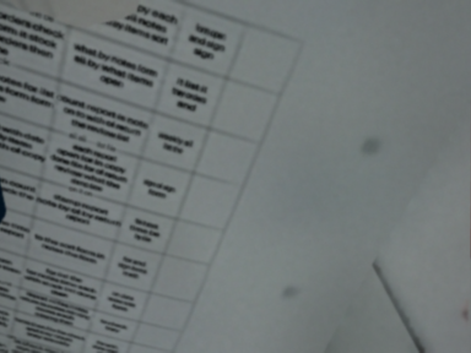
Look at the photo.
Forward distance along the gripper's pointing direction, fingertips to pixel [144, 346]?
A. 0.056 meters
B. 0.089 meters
B. 0.089 meters

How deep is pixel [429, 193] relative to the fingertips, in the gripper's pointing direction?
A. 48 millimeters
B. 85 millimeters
B. 85 millimeters

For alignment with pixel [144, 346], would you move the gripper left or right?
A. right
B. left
B. left

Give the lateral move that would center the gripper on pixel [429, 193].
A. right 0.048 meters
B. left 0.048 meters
A. right 0.048 meters

